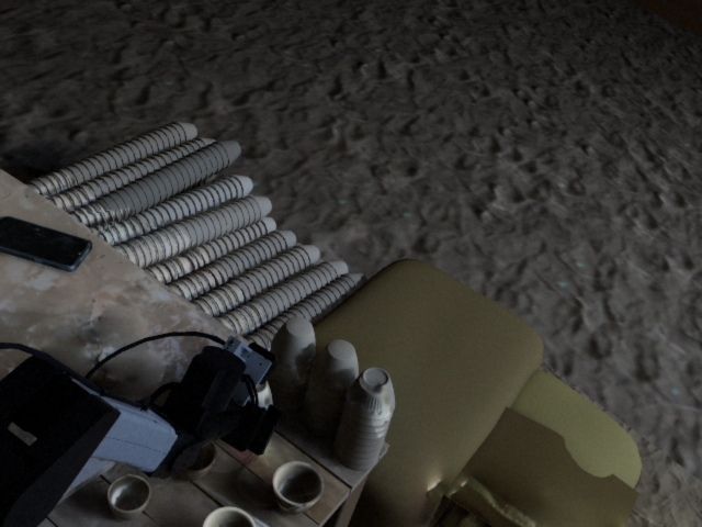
Prompt: How far is point (13,83) from the clay cup at pixel (368,395) in meters?
Response: approximately 2.07 m

Prompt: How far is point (0,215) from the smartphone at pixel (52,250) in meters?
Response: approximately 0.14 m

Prompt: How far is point (246,412) from point (576,370) in meters?
Response: approximately 1.40 m

Prompt: How far is point (279,157) from point (470,166) in meters?
Response: approximately 0.72 m

Prompt: For my depth test, please say which of the clay cup at pixel (368,395) and the smartphone at pixel (52,250) is the farther object.
Response: the smartphone

Prompt: What's the depth to point (470,166) in meters?
Response: approximately 2.82 m

Prompt: Taking point (576,370) as the closer one, how much farther is point (279,157) in meters?
Response: approximately 0.47 m

